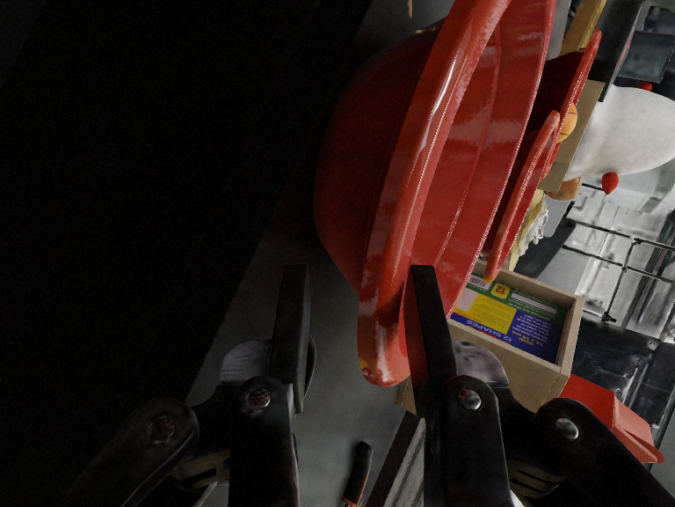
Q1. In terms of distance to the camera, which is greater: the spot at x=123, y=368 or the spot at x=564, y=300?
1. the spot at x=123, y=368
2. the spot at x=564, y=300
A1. 2

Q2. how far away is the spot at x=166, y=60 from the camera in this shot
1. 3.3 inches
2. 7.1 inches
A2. 2

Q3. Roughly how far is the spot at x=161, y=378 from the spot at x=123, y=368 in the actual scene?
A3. 0.7 inches

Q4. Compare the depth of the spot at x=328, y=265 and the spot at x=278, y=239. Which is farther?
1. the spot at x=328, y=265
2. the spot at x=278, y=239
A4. 1

